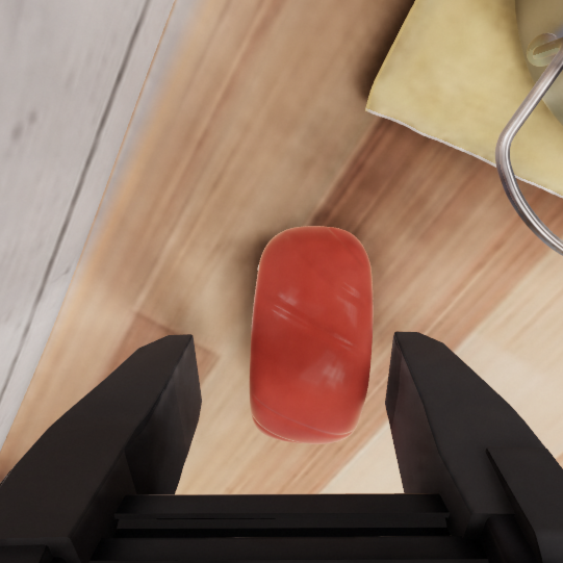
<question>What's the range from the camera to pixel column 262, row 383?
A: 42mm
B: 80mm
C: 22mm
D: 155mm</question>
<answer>B</answer>
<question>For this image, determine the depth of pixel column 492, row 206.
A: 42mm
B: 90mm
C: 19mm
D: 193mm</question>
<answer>B</answer>
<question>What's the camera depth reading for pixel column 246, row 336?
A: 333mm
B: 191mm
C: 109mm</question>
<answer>C</answer>
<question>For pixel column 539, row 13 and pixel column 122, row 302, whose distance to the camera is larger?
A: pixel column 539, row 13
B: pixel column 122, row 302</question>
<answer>B</answer>
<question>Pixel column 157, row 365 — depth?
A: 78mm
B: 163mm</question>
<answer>A</answer>
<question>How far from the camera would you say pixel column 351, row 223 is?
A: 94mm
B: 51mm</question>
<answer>A</answer>
